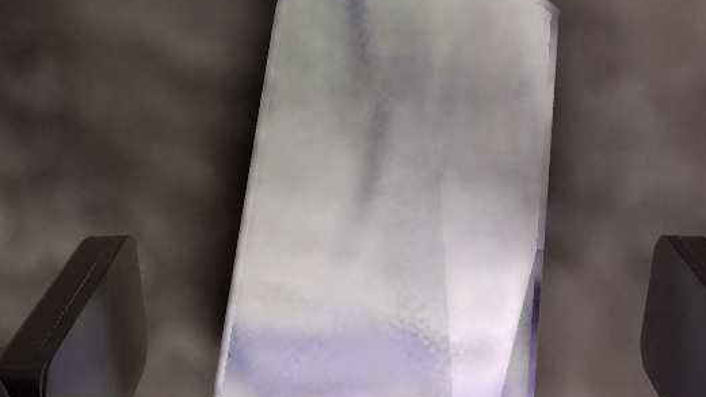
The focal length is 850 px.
1. How much farther into the scene does the spot at pixel (579, 128) lie than the spot at pixel (118, 388) (inches)?
1.1in
2. What's the spatial distance between the spot at pixel (579, 128) and the spot at pixel (254, 193) (inches)?
2.2in
3. The spot at pixel (564, 218) closer than the spot at pixel (72, 373)?
no
